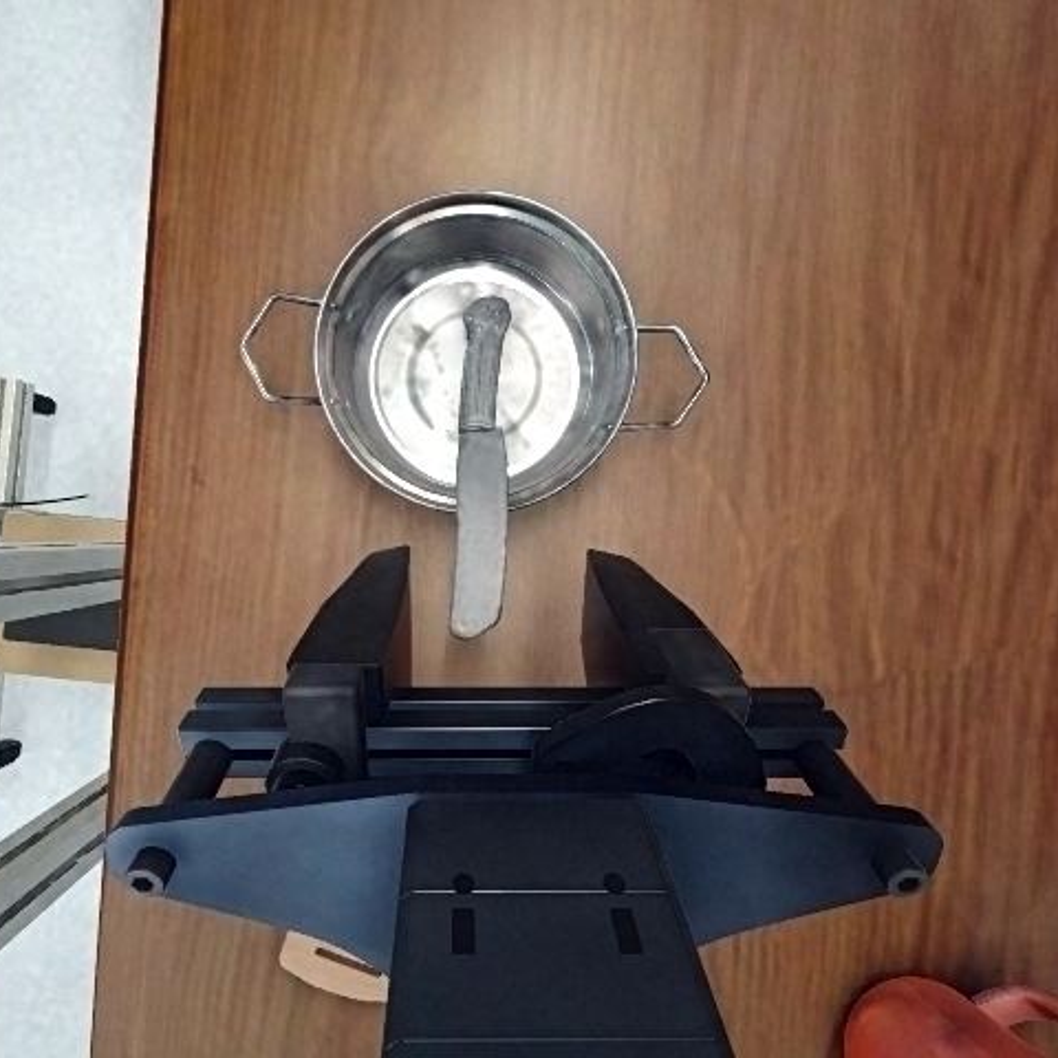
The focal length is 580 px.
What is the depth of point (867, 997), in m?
0.199
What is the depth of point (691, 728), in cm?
7.2
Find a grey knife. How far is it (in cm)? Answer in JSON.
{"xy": [486, 510], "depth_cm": 17.2}
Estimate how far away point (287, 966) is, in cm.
19.8
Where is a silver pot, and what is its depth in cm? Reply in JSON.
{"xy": [404, 283], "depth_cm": 20.4}
